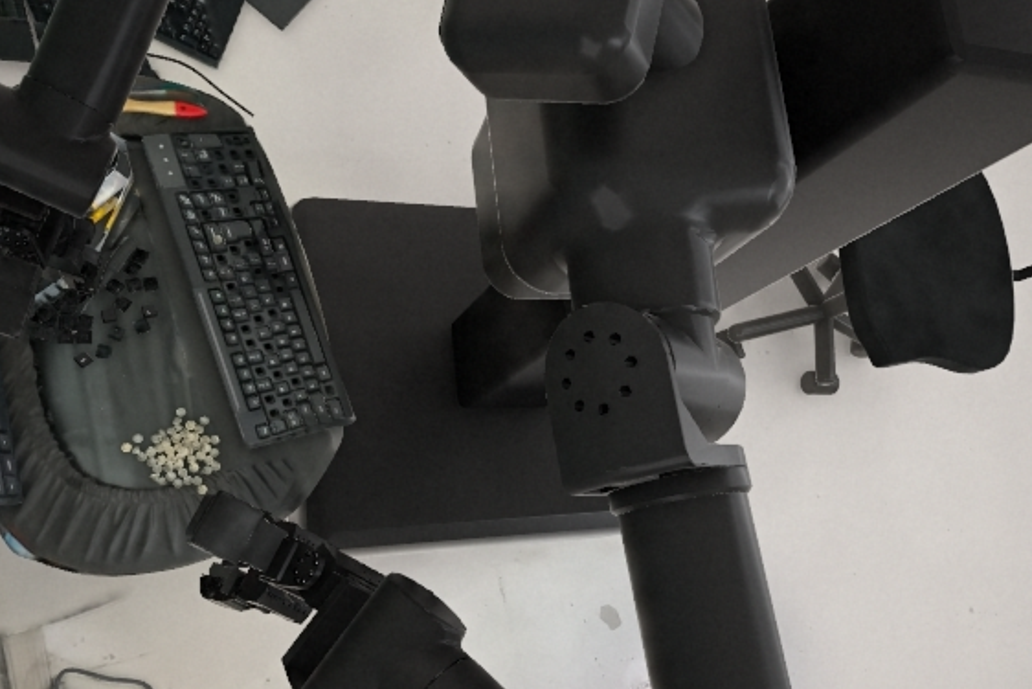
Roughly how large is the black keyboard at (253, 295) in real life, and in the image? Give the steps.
Physical size: about 42.4 cm
Opposite edges: (197, 130), (301, 435)
Size in pixels = sqrt((301 - 197)^2 + (435 - 130)^2) = 322 px
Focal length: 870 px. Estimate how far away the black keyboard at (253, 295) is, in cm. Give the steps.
Distance from the camera = focal length * physical size / size in pixels = 870 * 42.4 / 322 = 114.6 cm
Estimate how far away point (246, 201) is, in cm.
115.1
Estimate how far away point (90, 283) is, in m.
0.993
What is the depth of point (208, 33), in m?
1.633
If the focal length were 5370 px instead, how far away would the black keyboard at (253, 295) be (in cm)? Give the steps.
Distance from the camera = focal length * physical size / size in pixels = 5370 * 42.4 / 322 = 707.1 cm
